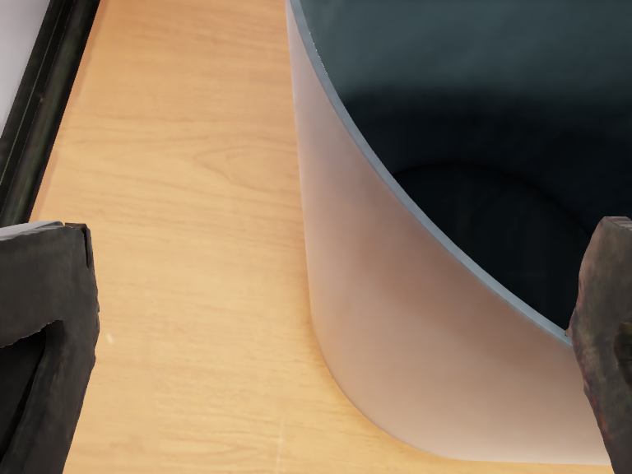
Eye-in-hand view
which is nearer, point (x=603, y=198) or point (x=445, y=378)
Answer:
Point (x=445, y=378)
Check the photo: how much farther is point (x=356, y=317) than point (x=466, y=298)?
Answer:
9.0 centimetres
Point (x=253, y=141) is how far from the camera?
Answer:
44.6 centimetres
